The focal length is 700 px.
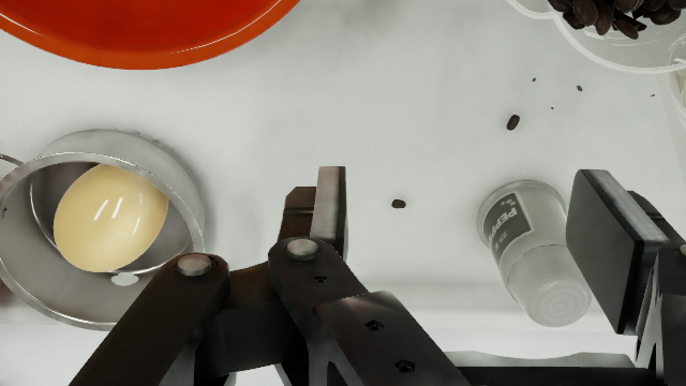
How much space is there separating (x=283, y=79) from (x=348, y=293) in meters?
0.219

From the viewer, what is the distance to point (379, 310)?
101 mm

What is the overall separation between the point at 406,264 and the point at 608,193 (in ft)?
0.747

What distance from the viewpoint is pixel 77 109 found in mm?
324

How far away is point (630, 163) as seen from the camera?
34.6 cm

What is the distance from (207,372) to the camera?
0.399 feet

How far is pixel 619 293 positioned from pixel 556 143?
0.210 metres

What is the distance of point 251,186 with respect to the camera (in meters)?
0.347

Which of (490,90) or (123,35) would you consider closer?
(123,35)

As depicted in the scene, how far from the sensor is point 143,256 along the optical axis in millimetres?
365

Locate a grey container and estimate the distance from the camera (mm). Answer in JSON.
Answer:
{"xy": [517, 219], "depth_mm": 327}

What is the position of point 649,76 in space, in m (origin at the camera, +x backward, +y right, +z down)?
(-0.323, 0.142, -0.054)

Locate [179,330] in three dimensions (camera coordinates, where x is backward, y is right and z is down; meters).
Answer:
(-0.103, -0.024, 0.020)

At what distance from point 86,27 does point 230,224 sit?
5.20 inches

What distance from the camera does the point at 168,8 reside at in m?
0.271

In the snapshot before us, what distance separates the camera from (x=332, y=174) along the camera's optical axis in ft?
0.516

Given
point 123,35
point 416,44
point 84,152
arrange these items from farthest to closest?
point 416,44 > point 84,152 > point 123,35

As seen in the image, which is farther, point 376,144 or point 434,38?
point 376,144
